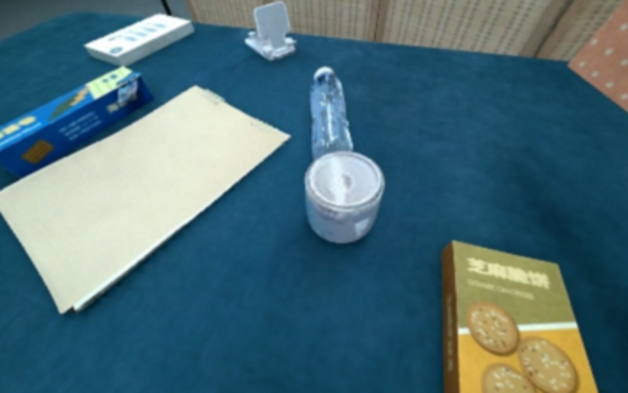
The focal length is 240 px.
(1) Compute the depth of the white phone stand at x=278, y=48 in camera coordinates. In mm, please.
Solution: Approximately 482 millimeters.
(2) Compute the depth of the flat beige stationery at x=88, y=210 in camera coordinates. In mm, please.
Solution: Approximately 274 millimeters.
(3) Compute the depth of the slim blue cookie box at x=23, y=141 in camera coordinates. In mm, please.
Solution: Approximately 302 millimeters.
